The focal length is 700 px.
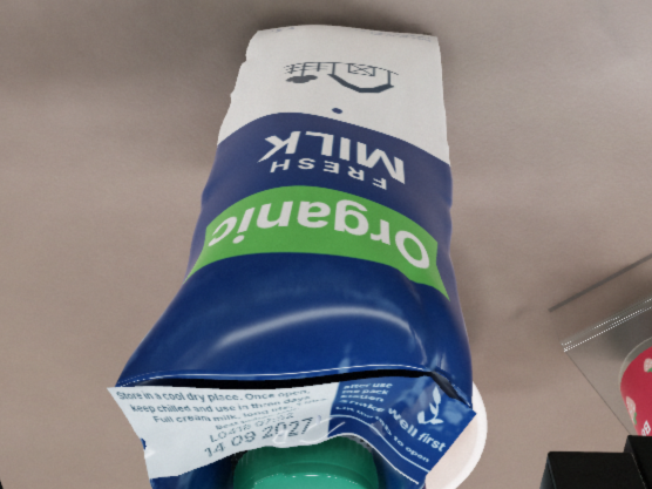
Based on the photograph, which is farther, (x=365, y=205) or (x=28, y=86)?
(x=28, y=86)

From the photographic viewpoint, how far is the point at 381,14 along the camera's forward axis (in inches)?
10.97

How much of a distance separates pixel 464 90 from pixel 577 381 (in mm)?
179

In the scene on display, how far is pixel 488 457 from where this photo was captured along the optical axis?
410 mm

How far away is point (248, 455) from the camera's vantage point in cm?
15.2

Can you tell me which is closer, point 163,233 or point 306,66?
point 306,66

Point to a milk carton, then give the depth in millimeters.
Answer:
(303, 365), 122 millimeters

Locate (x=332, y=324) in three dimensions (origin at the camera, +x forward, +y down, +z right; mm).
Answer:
(123, 14, 1)

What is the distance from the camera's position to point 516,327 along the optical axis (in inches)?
14.12

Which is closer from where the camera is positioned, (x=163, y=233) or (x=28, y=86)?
(x=28, y=86)

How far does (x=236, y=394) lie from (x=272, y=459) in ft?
0.11

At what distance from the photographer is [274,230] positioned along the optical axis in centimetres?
13.6

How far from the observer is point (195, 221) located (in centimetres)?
33.6

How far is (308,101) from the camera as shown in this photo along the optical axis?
0.19 metres

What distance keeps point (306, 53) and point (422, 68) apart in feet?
0.13

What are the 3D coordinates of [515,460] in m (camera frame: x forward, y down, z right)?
(0.410, 0.126, 0.111)

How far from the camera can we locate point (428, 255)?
140mm

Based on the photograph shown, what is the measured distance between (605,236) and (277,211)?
234mm
